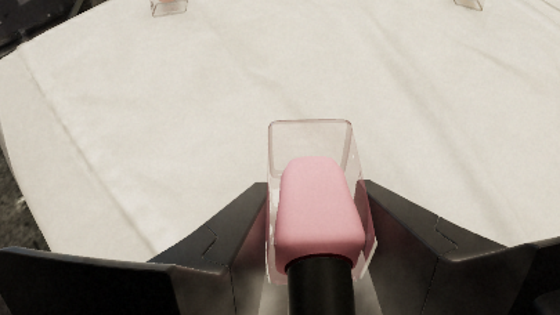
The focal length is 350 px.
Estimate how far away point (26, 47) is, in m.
0.234
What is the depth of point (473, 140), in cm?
15.5
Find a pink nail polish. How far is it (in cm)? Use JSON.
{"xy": [333, 207], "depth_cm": 8.6}
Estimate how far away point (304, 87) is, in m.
0.184
